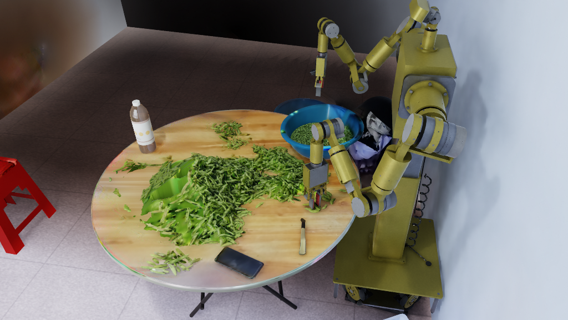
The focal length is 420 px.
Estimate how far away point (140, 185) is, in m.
1.833
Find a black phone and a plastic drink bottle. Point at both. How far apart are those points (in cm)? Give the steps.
Black phone: at (247, 264), depth ≈ 147.2 cm
Plastic drink bottle: at (143, 133), depth ≈ 194.0 cm
Offset in the image plane ≈ 72.1 cm
Depth offset = 194.0 - 147.2 = 46.8 cm
Straight-line distance = √(offset in the image plane² + depth offset²) = √(72.1² + 46.8²) = 86.0 cm
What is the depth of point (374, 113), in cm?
291.8
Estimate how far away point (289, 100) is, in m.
2.686
